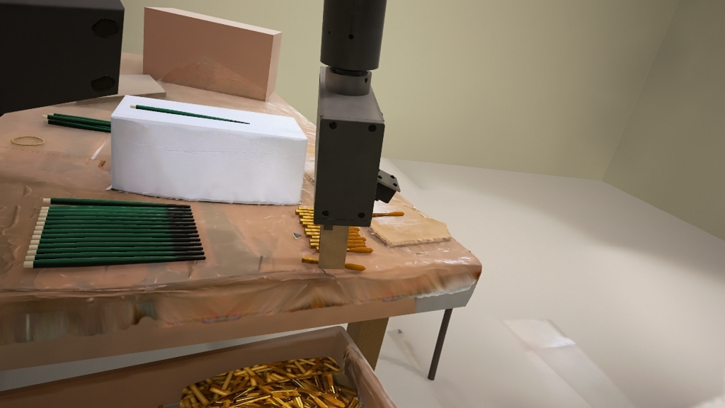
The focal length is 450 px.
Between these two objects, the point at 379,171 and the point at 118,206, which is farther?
the point at 118,206

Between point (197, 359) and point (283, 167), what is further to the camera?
point (283, 167)

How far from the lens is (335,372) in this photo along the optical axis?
1.792 ft

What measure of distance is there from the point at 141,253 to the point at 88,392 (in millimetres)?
172

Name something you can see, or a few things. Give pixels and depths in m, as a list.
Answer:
- brown cardboard box (219, 66): 1.080 m
- white box (192, 173): 0.518 m
- green stick (80, 120): 0.664 m

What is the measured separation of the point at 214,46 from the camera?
41.81 inches

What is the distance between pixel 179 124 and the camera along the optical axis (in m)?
0.502

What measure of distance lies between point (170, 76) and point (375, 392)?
91.7 centimetres

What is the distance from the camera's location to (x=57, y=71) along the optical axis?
0.103 m

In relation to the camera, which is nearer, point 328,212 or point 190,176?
point 328,212

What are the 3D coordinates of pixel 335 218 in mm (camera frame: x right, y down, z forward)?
(-20, 11, 334)

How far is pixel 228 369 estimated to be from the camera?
1.678 ft

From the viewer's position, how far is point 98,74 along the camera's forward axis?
4.33 inches

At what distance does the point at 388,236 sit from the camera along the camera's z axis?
531 millimetres

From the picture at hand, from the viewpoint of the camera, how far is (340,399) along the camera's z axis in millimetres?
504

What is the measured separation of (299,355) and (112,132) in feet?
1.095

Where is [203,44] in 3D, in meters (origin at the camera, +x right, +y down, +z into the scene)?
(-0.375, -0.375, 1.059)

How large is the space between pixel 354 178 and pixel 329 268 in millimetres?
144
